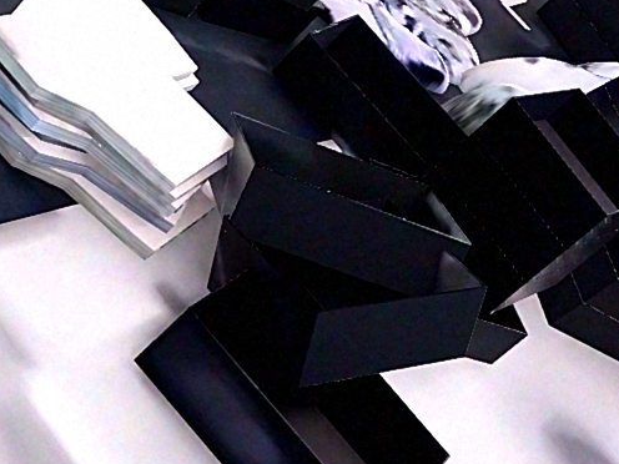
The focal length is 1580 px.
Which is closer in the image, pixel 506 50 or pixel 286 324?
pixel 286 324

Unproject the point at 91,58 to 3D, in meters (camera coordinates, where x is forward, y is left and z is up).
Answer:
(1.138, 0.157, 0.126)

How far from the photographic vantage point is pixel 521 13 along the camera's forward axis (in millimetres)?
2142

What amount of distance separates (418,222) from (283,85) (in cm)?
26.4

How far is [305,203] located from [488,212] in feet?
0.829

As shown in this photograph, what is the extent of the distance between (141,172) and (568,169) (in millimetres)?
382

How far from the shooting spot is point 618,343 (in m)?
1.578

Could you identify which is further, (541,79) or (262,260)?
(541,79)

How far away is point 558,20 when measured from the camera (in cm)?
216.9

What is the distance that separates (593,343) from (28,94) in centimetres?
71.6

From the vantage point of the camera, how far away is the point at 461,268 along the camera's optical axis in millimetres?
1154

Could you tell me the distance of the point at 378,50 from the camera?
1.576 meters

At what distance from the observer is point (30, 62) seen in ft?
3.534

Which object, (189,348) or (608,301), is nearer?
(189,348)

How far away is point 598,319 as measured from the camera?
1542 mm

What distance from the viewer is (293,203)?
1.136 meters

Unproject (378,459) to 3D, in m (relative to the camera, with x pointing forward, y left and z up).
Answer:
(1.157, -0.051, -0.166)
